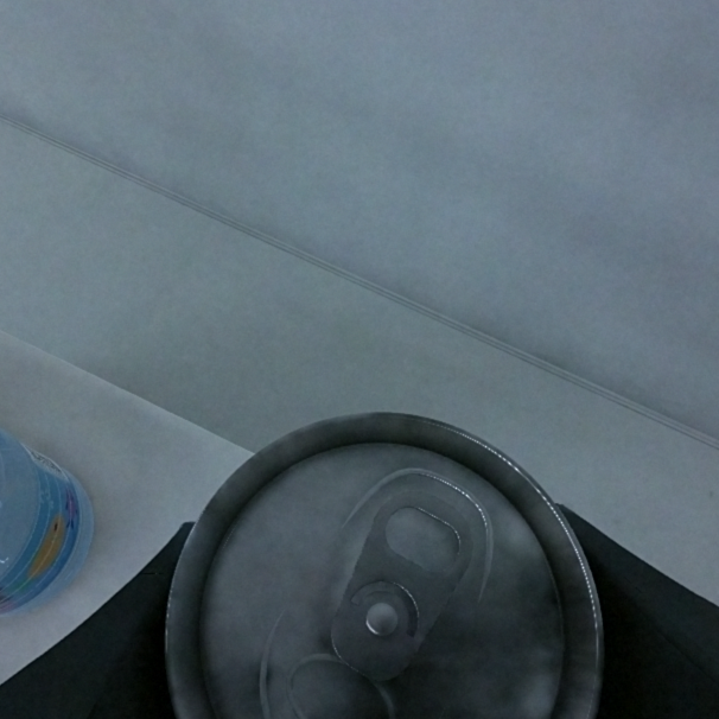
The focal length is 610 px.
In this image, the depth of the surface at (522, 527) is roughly 8.4 cm.
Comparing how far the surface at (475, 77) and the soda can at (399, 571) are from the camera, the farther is the surface at (475, 77).
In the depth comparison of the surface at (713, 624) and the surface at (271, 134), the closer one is the surface at (713, 624).
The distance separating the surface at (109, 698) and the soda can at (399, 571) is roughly 3.7 cm.
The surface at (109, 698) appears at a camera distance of 6.5 cm.
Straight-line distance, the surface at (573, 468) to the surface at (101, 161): 45.2 cm.
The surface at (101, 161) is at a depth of 52.4 cm.
